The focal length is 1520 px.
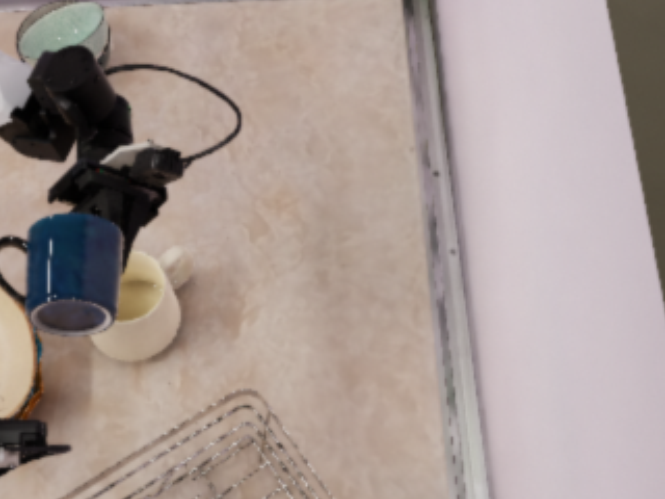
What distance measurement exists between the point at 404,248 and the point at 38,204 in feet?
1.410

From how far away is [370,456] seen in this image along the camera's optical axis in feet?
5.338

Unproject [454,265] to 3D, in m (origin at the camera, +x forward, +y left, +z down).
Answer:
(1.754, -0.140, 0.018)

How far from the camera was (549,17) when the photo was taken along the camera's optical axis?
1052 millimetres

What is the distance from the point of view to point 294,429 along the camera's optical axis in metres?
1.643

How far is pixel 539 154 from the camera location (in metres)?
1.140

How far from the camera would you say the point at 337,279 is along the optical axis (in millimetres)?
1727

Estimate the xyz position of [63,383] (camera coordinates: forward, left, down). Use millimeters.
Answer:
(1672, 293, 146)

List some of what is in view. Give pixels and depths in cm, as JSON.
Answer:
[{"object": "dark blue mug", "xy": [55, 279], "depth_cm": 137.2}]

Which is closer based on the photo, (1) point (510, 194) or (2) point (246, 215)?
(1) point (510, 194)

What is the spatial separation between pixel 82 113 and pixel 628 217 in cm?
75.5

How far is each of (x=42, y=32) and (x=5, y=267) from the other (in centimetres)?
30.2

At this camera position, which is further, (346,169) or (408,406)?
(346,169)

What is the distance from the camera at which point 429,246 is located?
1766 millimetres

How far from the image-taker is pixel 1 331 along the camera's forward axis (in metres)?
1.637

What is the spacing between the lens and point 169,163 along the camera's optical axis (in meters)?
1.421

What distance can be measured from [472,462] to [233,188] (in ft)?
1.399
